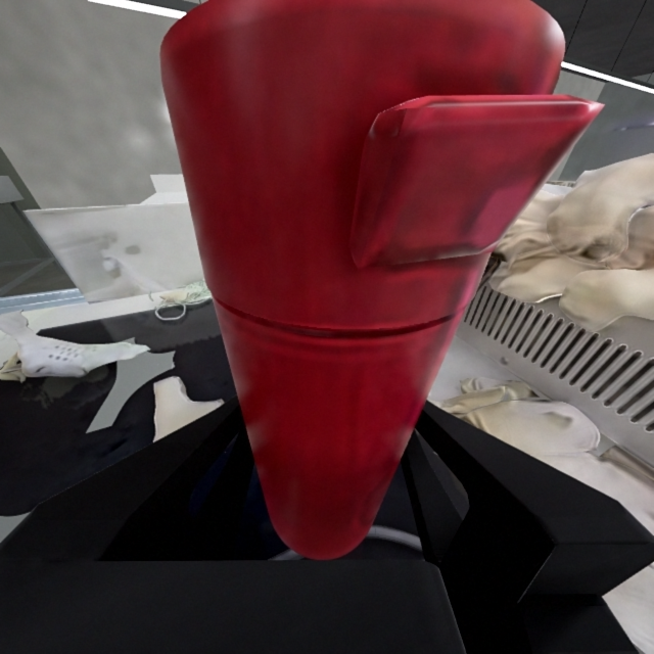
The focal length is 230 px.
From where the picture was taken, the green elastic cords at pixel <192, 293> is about 41.6 cm away.
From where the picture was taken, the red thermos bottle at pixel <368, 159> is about 2.2 cm away.
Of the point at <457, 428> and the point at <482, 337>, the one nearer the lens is the point at <457, 428>.
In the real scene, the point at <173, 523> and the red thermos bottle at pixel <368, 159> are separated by 7.5 cm, point to point.
